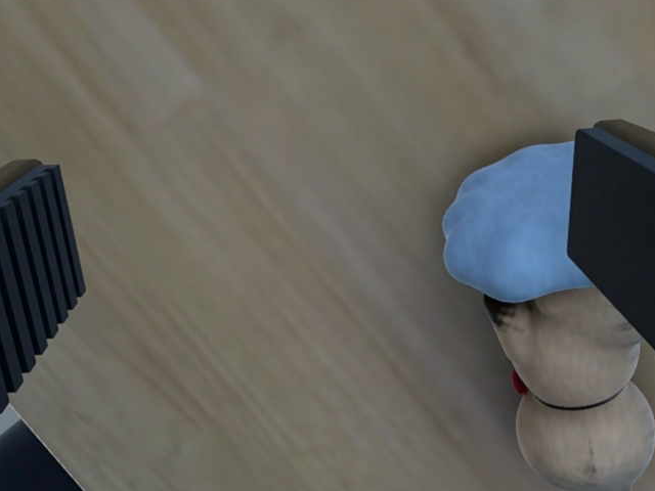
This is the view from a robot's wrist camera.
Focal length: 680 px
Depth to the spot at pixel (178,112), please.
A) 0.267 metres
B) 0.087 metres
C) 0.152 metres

A)

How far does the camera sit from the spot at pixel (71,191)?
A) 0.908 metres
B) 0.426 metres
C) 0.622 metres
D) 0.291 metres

D)

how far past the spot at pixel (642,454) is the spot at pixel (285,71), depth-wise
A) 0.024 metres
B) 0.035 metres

B)

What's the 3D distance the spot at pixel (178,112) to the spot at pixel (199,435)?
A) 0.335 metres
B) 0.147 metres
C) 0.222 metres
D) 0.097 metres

B)

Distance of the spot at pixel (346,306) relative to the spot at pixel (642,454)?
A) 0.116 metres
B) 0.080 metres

A)

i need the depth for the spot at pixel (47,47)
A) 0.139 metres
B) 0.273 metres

B)

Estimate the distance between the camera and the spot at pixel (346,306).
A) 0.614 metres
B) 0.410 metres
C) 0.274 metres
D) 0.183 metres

C)

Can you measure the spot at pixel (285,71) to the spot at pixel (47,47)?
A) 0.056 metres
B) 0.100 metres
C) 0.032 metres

B)

